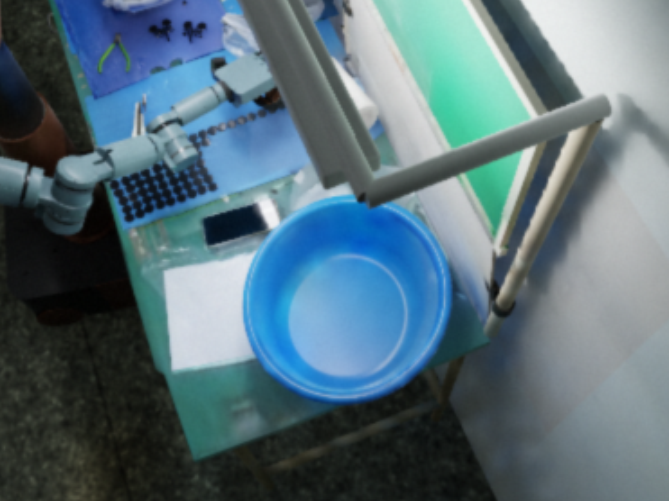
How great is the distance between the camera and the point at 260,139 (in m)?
1.835

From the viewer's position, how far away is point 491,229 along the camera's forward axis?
1.307 metres

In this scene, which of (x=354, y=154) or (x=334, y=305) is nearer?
(x=354, y=154)

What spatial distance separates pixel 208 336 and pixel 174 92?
600 mm

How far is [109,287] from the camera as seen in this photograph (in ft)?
7.997

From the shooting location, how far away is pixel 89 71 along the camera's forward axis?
6.305 feet

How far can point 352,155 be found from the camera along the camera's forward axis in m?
0.876

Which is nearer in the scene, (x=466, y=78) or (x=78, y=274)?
(x=466, y=78)

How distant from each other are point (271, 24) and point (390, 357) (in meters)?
0.826

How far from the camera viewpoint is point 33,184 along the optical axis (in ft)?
4.688

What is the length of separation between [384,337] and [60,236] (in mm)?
1268

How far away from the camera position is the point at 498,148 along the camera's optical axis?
0.877 m

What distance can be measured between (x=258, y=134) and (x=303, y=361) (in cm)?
53.4

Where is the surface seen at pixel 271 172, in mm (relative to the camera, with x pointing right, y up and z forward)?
(-139, 172, 1801)

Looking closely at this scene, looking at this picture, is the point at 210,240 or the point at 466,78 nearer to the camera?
the point at 466,78

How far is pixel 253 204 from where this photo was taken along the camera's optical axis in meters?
1.761

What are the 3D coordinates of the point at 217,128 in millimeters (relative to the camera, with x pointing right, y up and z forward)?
(-265, 275, 1846)

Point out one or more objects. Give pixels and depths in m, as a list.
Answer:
- blue plastic basin (316, 325): 1.660 m
- dark blue sheet (82, 24): 1.978 m
- mobile phone (217, 226): 1.744 m
- light blue sheet (233, 154): 1.823 m
